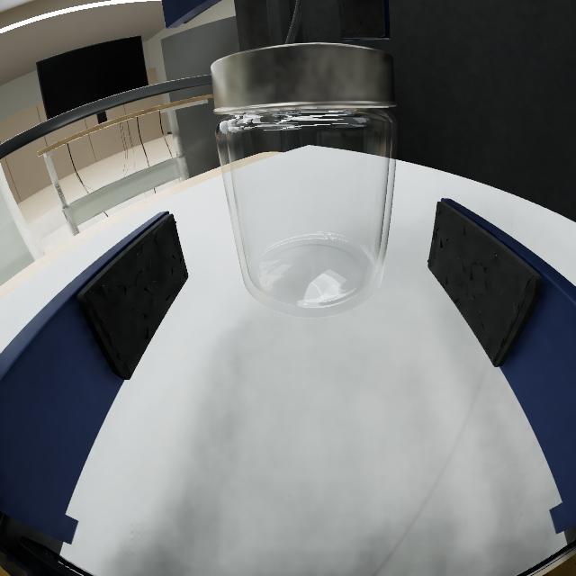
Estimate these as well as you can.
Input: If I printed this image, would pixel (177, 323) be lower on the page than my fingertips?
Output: Yes.
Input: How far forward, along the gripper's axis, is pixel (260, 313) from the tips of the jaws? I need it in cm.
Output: Something like 2 centimetres.
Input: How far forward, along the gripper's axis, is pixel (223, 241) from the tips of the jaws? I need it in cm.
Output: Something like 9 centimetres.
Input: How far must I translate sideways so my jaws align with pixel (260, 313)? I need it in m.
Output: Approximately 0.02 metres to the left.
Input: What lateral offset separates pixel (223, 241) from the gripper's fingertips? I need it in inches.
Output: It's 2 inches to the left.
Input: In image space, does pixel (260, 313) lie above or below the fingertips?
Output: In the image, pixel (260, 313) is below the fingertips.
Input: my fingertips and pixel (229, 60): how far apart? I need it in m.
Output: I'd put it at 0.06 metres.
